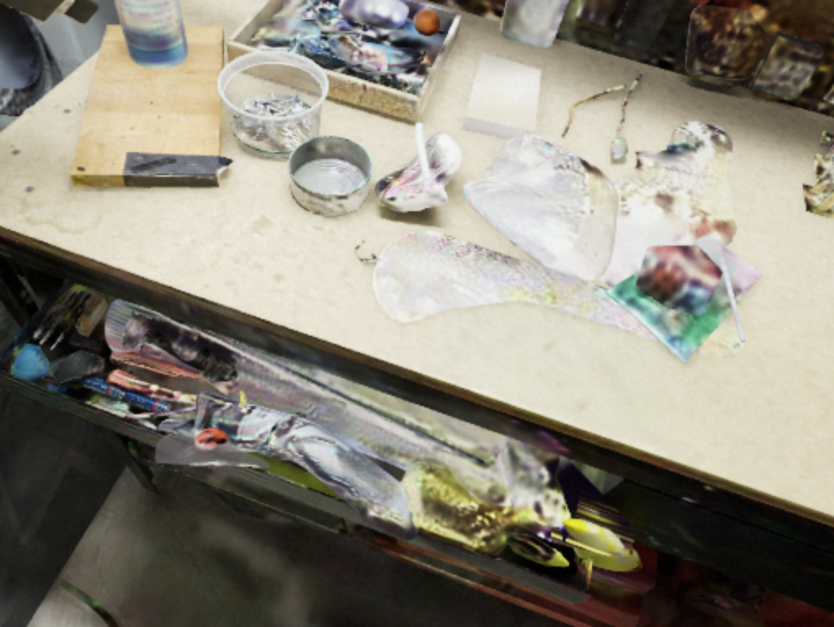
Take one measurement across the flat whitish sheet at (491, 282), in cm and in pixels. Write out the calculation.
True size ≈ 23.8 cm
Opposite edges: (374, 273), (608, 291)
Size in the image = sqrt((608 - 374)^2 + (291 - 273)^2) = 235 px
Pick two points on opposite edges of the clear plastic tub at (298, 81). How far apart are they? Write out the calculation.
True size ≈ 9.5 cm
Opposite edges: (227, 104), (322, 104)
Size in the image = 322 - 227 = 95 px
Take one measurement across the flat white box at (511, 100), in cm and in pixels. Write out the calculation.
True size ≈ 8.6 cm
Opposite edges: (471, 90), (537, 107)
Size in the image = sqrt((537 - 471)^2 + (107 - 90)^2) = 68 px
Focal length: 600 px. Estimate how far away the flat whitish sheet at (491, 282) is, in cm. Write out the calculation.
Distance = focal length * true size / size in the image = 600 * 23.8 / 235 = 60.8 cm
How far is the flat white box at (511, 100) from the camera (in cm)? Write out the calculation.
Distance = focal length * true size / size in the image = 600 * 8.6 / 68 = 75.9 cm
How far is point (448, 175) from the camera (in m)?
0.621
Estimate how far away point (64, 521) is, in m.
1.218
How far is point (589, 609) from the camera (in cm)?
102.5
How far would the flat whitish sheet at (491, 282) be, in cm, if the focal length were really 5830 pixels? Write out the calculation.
Distance = focal length * true size / size in the image = 5830 * 23.8 / 235 = 590.4 cm
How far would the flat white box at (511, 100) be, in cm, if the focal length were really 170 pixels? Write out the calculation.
Distance = focal length * true size / size in the image = 170 * 8.6 / 68 = 21.5 cm
